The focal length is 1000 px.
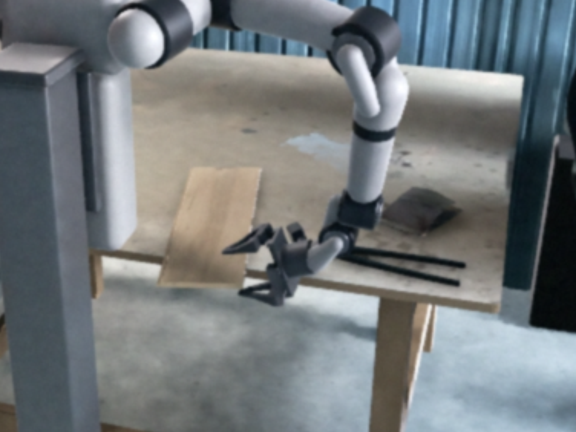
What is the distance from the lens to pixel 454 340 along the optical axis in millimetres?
2994

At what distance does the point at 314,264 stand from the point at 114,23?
0.509 metres

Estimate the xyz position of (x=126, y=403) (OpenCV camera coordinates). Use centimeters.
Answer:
(-43.3, 50.5, 265.2)

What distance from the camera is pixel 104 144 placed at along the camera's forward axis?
1.443 metres

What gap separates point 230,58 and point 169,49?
148.5cm

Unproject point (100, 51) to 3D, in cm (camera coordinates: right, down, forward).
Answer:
(-26.4, -23.2, 138.7)

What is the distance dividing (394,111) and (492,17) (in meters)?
1.627

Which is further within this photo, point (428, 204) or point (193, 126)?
point (193, 126)

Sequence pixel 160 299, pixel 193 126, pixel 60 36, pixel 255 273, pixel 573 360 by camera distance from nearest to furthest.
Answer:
1. pixel 60 36
2. pixel 255 273
3. pixel 193 126
4. pixel 573 360
5. pixel 160 299

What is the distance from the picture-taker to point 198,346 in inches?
114.58

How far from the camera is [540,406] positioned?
8.935 feet

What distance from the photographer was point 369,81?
1374 millimetres

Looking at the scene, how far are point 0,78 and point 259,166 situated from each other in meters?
0.912

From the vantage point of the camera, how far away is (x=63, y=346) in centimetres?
144.7

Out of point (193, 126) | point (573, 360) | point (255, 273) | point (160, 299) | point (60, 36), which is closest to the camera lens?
point (60, 36)

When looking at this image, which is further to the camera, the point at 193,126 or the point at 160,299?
the point at 160,299

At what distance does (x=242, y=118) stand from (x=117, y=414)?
86.1 centimetres

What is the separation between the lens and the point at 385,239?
1.838 m

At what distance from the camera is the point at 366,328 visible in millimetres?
3036

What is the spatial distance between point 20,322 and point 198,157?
799 millimetres

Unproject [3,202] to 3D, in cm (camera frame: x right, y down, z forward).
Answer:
(-39.6, -1.8, 136.2)

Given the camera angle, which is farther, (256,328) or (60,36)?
(256,328)

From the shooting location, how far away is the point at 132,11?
1.322 metres
